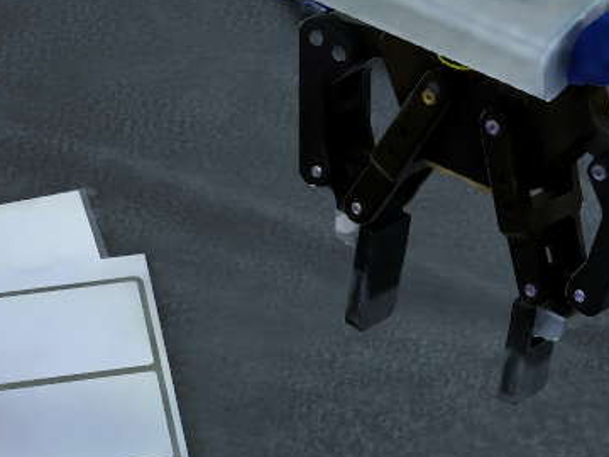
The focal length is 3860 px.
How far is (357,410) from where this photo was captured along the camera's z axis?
1.508 m

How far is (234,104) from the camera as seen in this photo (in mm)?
1634

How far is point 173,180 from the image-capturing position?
62.99 inches

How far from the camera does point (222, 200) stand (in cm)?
159.1

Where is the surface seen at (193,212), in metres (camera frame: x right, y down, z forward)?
(-0.045, -0.007, 1.586)

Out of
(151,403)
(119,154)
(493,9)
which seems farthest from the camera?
(119,154)

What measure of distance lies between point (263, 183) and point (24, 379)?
14.8cm

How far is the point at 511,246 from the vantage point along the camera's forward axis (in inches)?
49.42

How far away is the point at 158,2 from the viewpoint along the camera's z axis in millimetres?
1680

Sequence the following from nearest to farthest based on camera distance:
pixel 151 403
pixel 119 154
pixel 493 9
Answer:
pixel 493 9, pixel 151 403, pixel 119 154

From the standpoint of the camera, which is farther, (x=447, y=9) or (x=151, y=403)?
(x=151, y=403)

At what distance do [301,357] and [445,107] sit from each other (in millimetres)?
292

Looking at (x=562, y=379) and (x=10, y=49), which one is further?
(x=10, y=49)

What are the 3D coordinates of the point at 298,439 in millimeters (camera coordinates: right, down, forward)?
(-2, 82, 1497)

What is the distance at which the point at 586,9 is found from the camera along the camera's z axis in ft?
3.701

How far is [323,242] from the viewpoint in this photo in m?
1.572

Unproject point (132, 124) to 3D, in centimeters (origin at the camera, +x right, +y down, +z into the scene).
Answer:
(-7.2, -4.4, 162.4)

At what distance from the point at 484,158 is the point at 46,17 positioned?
456mm

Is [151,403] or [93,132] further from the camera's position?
[93,132]

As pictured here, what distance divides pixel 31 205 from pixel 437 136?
0.357 meters

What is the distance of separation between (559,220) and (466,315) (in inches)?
10.99

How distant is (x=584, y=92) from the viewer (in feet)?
4.028

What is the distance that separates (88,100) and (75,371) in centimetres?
16.2
